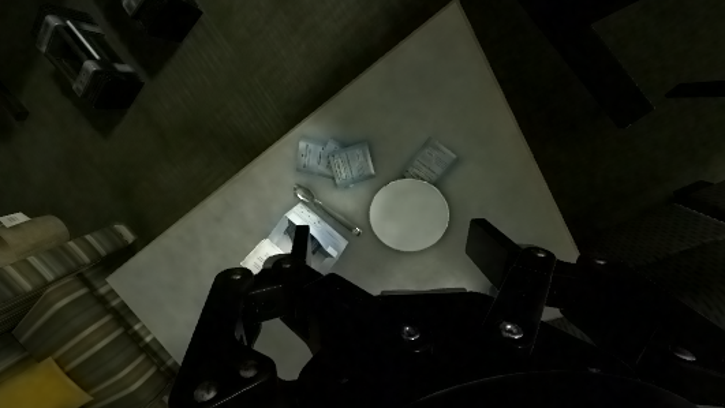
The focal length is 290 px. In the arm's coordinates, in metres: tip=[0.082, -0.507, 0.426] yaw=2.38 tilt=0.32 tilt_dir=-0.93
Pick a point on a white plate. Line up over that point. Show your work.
White plate: at (419, 204)
Where the gripper would land: (412, 146)
Gap right in the picture ≈ 0.019 m
Gap up in the picture ≈ -0.099 m
Picture right, in the arm's axes = (cos(yaw), sin(yaw)) = (cos(2.38), sin(2.38)) = (-0.724, 0.690)
Picture up, in the arm's axes = (-sin(yaw), cos(yaw)) = (-0.690, -0.724)
Move = gap right × picture right + gap up × picture up = 0.019 × (-0.724, 0.690) + (-0.099) × (-0.690, -0.724) = (0.055, 0.085) m
Target = tip + move = (0.082, -0.507) + (0.055, 0.085) = (0.137, -0.422) m
Length of the move = √(0.055² + 0.085²) = 0.101 m
Lined up before the move (within 0.02 m)? 0.101 ≥ 0.02, so no
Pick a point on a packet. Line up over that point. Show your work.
Packet: at (432, 165)
Where the gripper would land: (412, 146)
Gap right in the picture ≈ 0.034 m
Gap up in the picture ≈ -0.031 m
Picture right, in the arm's axes = (cos(yaw), sin(yaw)) = (cos(2.38), sin(2.38)) = (-0.724, 0.690)
Picture up, in the arm's axes = (-sin(yaw), cos(yaw)) = (-0.690, -0.724)
Move = gap right × picture right + gap up × picture up = 0.034 × (-0.724, 0.690) + (-0.031) × (-0.690, -0.724) = (-0.003, 0.046) m
Target = tip + move = (0.082, -0.507) + (-0.003, 0.046) = (0.079, -0.461) m
Length of the move = √((-0.003)² + 0.046²) = 0.046 m
Lined up before the move (within 0.02 m)? 0.046 ≥ 0.02, so no
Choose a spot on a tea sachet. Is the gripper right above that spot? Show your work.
Tea sachet: at (347, 172)
Where the gripper would land: (412, 146)
Gap right in the picture ≈ -0.114 m
Gap up in the picture ≈ -0.045 m
Picture right, in the arm's axes = (cos(yaw), sin(yaw)) = (cos(2.38), sin(2.38)) = (-0.724, 0.690)
Picture up, in the arm's axes = (-sin(yaw), cos(yaw)) = (-0.690, -0.724)
Move = gap right × picture right + gap up × picture up = -0.114 × (-0.724, 0.690) + (-0.045) × (-0.690, -0.724) = (0.114, -0.046) m
Target = tip + move = (0.082, -0.507) + (0.114, -0.046) = (0.196, -0.553) m
Length of the move = √(0.114² + (-0.046)²) = 0.123 m
Lined up (within 0.02 m)? 0.123 ≥ 0.02, so no
